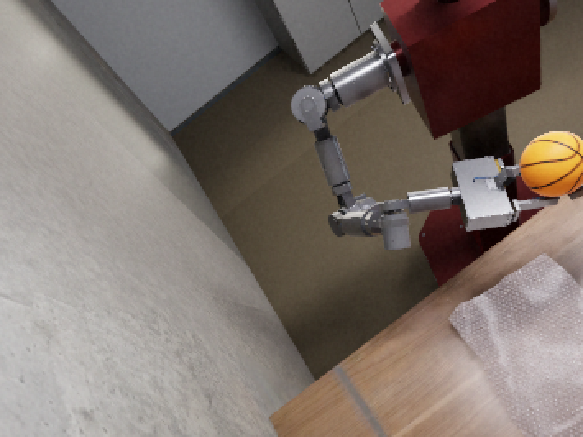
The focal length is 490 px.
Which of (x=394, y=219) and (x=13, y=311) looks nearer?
(x=13, y=311)

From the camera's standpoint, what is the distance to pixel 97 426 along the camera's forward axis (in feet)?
2.01

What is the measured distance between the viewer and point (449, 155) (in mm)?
2452

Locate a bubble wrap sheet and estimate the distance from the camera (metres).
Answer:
(552, 365), 1.019 metres

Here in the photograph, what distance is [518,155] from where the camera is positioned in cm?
229.1

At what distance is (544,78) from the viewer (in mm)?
2454

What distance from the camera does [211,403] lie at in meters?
0.97

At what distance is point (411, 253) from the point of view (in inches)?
88.78

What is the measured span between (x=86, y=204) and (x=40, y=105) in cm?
37.8

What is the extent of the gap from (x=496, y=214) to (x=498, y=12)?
39.3 centimetres

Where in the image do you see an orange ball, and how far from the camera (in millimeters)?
[562, 171], 871 millimeters

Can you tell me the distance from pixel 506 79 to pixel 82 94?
4.813ft

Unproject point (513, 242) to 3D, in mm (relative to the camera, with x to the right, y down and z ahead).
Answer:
(546, 63, 1198)

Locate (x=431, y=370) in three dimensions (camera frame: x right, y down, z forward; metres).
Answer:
(0.326, 0.357, 1.119)

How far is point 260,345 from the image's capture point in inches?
65.37

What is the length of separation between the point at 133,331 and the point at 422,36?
2.581ft

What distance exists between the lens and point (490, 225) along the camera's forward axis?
956mm
